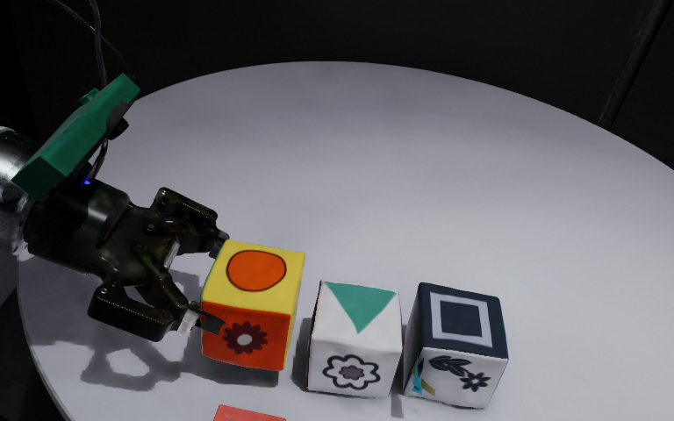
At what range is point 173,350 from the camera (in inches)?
20.03

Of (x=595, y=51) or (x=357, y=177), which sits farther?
(x=595, y=51)

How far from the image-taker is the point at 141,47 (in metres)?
1.280

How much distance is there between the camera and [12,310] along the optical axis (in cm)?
143.5

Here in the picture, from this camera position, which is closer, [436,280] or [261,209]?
[436,280]

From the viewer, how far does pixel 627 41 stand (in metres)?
1.167

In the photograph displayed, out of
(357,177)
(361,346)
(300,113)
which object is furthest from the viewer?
(300,113)

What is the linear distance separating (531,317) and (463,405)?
0.160m

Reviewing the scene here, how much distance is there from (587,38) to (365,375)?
102.0cm

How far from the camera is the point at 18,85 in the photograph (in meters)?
1.381

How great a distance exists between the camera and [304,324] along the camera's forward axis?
0.553 meters

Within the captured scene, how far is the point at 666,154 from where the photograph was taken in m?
1.334

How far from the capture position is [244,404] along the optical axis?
0.472 metres

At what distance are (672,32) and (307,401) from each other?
1.157 metres

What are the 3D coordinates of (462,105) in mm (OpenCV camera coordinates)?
(243, -202, 1032)

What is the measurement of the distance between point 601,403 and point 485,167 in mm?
420

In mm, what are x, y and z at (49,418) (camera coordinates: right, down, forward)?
(-647, 470, 1205)

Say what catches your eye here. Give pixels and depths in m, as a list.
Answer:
- cube toy (347, 313): 0.464 m
